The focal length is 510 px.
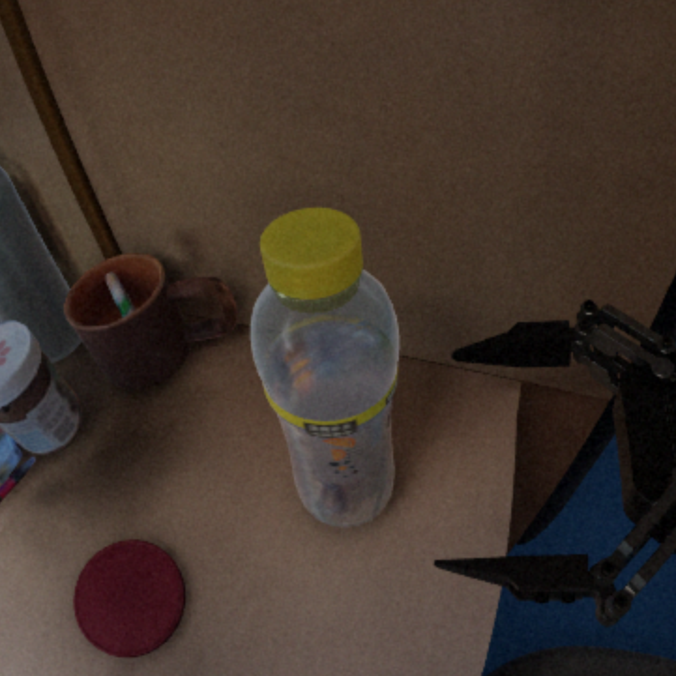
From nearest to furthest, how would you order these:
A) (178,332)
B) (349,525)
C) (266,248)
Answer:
(266,248) → (349,525) → (178,332)

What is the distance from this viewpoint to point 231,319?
1.455 feet

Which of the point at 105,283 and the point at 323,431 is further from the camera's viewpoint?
the point at 105,283

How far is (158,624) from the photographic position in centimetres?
30.3

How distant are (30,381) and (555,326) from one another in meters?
0.37

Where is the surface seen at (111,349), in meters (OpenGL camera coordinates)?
(-0.189, -0.007, -0.399)

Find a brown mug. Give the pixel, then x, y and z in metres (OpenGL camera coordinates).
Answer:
(161, 341), at (-0.151, -0.002, -0.423)

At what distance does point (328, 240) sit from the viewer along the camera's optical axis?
0.635 ft

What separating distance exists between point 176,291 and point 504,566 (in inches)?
13.42

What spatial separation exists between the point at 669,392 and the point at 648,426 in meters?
0.02

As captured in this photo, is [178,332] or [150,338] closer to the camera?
[150,338]

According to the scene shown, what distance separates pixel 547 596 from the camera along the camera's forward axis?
16.0 centimetres

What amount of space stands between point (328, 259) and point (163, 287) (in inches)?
10.50

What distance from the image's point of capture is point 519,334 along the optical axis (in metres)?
0.23

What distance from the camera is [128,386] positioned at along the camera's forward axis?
0.44 meters

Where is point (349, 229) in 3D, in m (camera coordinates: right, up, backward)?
(0.005, 0.043, -0.197)

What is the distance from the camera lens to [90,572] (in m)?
0.33

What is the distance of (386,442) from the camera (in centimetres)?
29.1
